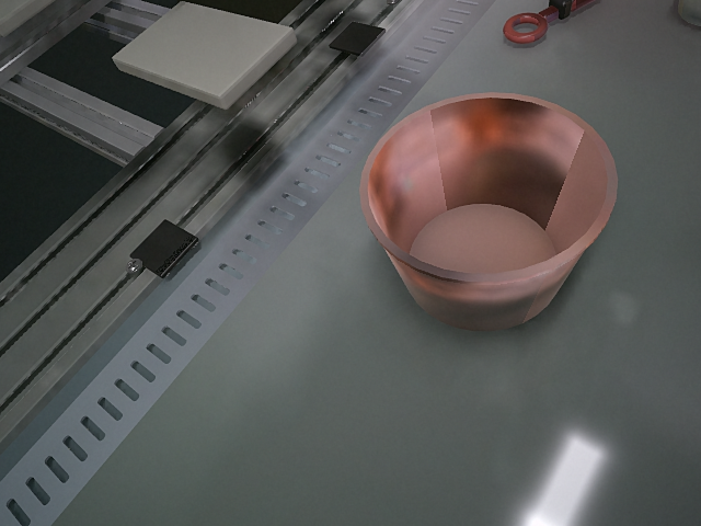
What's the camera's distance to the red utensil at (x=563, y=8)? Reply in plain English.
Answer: I'd estimate 12.7in.
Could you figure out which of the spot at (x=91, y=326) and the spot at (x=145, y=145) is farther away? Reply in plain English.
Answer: I think the spot at (x=145, y=145).
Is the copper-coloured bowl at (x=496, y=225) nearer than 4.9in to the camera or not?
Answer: no
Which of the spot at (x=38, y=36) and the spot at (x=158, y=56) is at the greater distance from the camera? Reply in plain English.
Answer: I'd go with the spot at (x=38, y=36).
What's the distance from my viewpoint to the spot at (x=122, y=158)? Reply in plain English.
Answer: The depth is 15.2in.
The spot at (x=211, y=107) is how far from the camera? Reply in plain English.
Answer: The spot at (x=211, y=107) sits about 14.7in away.
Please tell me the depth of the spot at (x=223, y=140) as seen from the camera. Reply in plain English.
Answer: It's 13.3in away.
